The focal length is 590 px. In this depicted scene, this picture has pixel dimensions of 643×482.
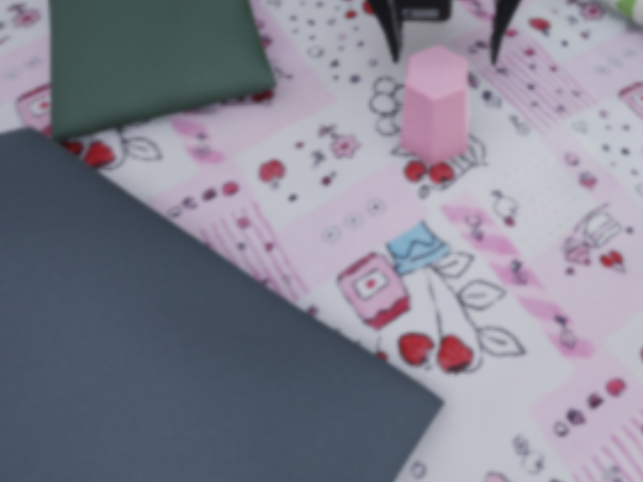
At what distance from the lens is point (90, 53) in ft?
1.814

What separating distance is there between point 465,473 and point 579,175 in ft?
0.872

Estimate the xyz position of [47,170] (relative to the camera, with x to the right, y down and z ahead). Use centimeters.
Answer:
(-19.9, -5.8, 48.0)

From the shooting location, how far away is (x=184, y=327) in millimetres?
392

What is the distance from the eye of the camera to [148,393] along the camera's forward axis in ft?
1.153

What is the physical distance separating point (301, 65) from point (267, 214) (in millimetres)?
174

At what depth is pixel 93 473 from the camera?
316mm

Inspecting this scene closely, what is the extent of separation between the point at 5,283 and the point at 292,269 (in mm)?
198

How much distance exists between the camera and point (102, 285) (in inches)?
15.78

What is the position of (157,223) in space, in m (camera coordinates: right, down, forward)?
(-0.117, -0.017, 0.468)

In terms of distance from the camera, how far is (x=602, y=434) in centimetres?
41.0

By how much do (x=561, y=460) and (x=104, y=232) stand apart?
35.4cm

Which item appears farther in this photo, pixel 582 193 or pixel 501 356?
pixel 582 193

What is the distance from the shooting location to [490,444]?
426 mm

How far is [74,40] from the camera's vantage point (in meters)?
0.564
